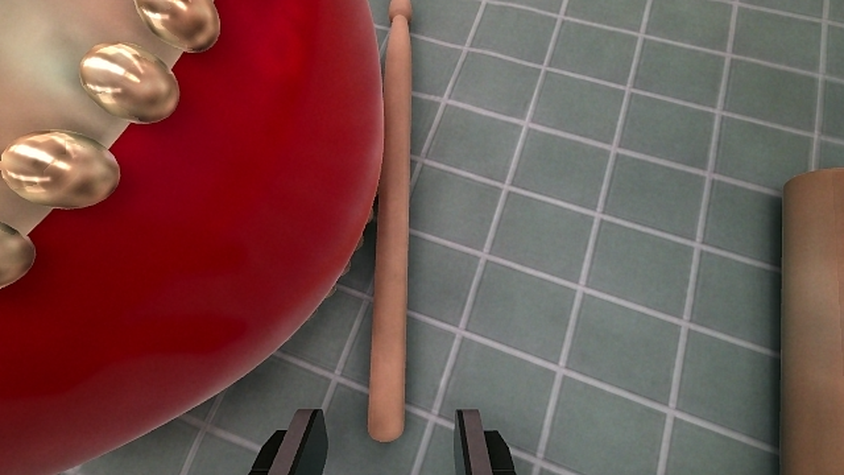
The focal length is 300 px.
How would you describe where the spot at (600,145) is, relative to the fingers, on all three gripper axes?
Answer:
right: 10.8 centimetres, up: 7.7 centimetres, forward: 11.0 centimetres
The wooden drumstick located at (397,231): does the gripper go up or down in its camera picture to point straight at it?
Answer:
up
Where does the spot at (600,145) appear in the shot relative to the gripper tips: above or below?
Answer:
above
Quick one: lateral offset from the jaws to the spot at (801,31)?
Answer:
right: 23.1 centimetres
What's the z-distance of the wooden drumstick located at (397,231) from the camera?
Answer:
14.5 centimetres
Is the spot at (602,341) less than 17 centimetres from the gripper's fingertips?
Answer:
yes
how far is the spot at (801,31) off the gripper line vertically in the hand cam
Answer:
up: 13.8 centimetres
